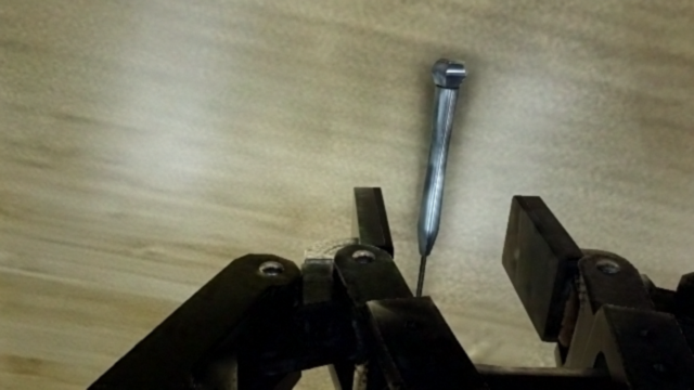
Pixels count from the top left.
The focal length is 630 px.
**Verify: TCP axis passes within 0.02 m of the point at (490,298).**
no

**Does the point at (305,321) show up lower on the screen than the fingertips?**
yes

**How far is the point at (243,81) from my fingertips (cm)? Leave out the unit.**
7.9

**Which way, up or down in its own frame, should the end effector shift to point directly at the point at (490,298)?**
down

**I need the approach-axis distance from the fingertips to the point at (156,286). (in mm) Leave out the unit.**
43

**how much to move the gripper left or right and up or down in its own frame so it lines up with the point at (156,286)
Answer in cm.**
left: 9.4 / down: 4.4

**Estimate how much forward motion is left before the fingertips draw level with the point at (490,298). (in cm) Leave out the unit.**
4.2

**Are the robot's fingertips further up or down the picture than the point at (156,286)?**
up

